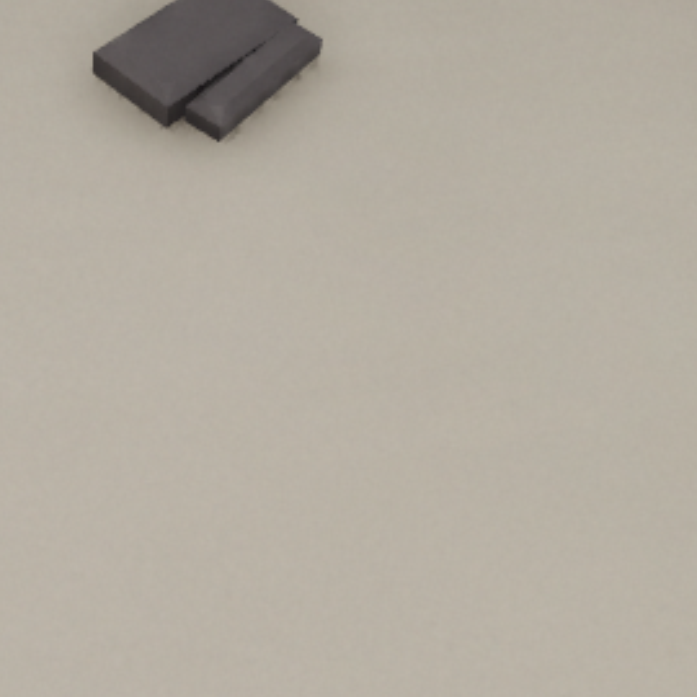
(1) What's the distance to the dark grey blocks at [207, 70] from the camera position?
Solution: 20.1 cm
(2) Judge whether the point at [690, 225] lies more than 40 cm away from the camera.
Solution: nope
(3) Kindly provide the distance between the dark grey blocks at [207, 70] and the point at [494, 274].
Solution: 4.0 cm
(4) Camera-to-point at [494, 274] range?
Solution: 19.4 cm
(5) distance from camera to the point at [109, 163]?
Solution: 19.7 cm
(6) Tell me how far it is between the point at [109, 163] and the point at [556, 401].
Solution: 5.5 cm
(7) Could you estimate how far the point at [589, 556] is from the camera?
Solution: 17.4 cm
